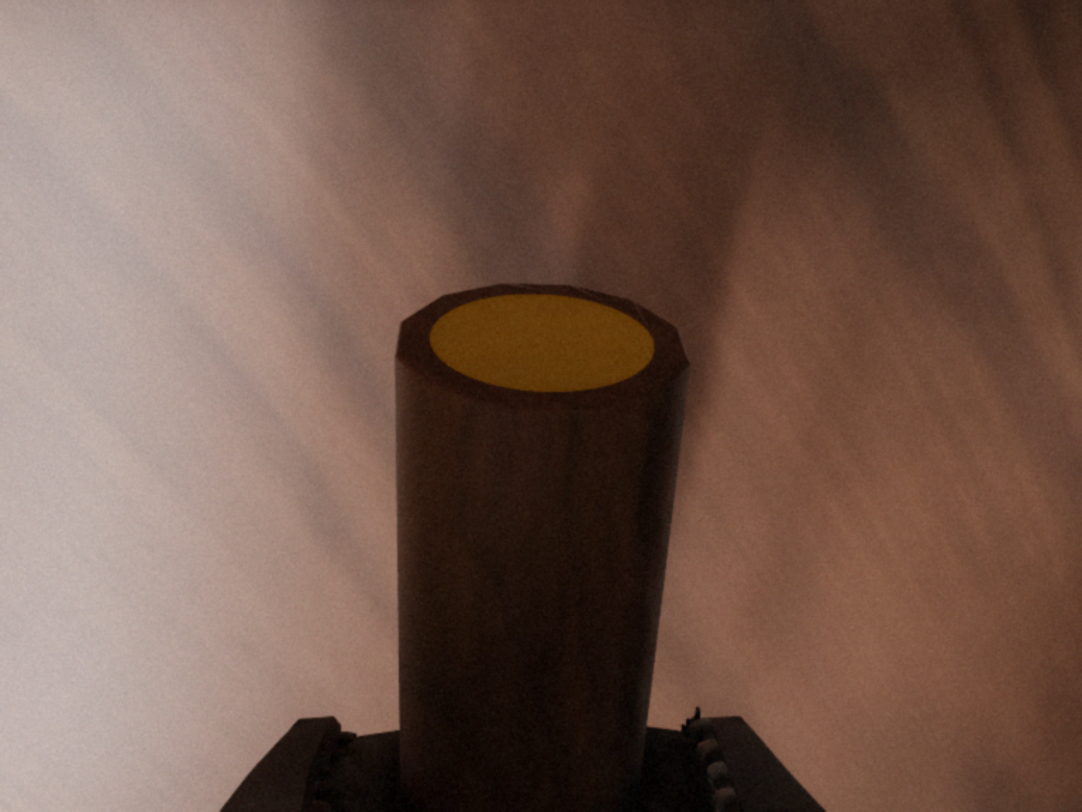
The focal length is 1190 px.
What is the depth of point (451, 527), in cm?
7.2
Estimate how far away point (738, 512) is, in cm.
16.6
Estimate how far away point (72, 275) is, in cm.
14.0
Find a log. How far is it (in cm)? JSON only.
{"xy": [578, 563], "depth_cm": 7.1}
